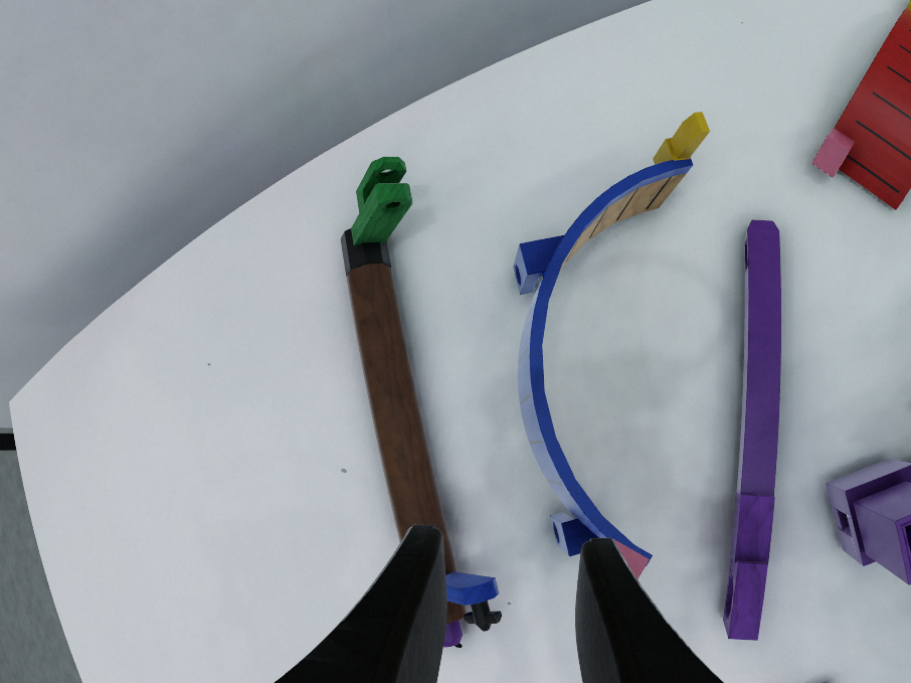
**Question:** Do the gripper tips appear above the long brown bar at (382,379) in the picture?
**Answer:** no

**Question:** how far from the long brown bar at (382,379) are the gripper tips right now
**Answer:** 201mm

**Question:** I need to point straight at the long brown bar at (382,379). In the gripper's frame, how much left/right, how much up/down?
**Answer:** 69mm left, then 40mm down

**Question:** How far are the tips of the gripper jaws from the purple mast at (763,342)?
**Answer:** 191mm

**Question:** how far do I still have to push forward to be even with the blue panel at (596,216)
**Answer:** 158mm

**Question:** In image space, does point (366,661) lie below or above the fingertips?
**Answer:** below

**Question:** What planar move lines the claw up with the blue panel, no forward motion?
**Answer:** 34mm right, then 46mm up

